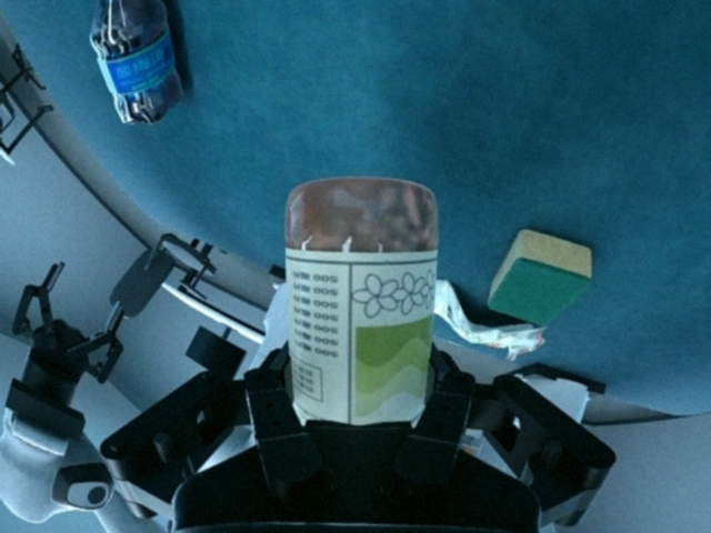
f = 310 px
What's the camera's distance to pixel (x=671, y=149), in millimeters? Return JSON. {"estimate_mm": 98}
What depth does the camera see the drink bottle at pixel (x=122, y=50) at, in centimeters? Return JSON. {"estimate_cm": 12.8}
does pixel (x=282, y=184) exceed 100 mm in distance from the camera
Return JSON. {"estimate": true}
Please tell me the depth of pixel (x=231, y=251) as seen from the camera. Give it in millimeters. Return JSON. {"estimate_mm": 593}
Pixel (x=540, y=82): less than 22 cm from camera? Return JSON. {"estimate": true}
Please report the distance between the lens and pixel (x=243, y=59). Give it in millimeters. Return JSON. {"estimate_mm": 176}
